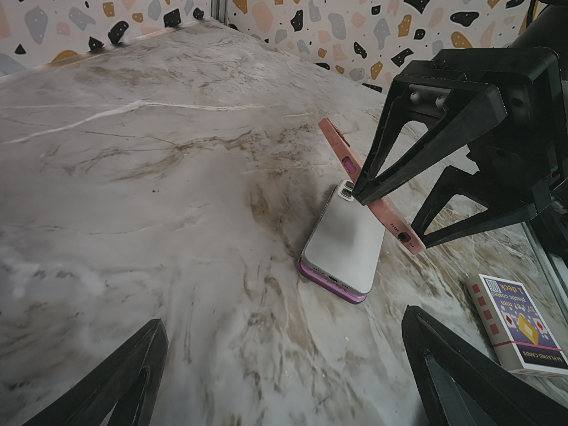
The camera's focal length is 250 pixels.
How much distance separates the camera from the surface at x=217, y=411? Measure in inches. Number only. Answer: 6.3
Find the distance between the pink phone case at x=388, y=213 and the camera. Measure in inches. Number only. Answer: 6.0
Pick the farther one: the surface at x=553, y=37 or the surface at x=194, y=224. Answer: surface at x=194, y=224
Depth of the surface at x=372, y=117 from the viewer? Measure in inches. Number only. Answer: 19.8
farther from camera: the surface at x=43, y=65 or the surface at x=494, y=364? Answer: surface at x=43, y=65
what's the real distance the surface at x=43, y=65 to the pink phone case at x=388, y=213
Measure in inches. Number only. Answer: 18.5
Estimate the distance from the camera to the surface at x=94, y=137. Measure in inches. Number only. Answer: 10.8
